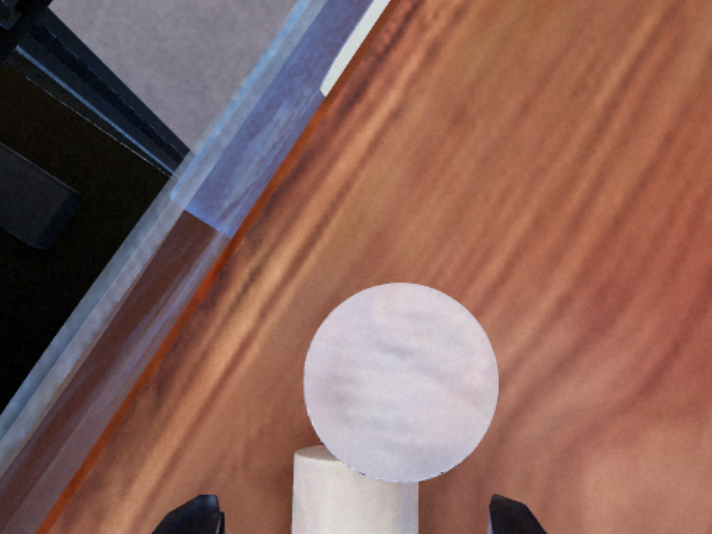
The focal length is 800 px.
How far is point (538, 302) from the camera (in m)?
0.21
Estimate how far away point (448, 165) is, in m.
0.22
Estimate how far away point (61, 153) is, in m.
0.75
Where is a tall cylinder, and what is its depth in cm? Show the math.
Position in the image: (398, 352)
Opposite edges: (400, 282), (400, 483)
Apparent size = 483 - 282 = 201 px
True size ≈ 3.0 cm
Depth = focal length × true size / apparent size = 800 × 3.0 / 201 = 11.9 cm
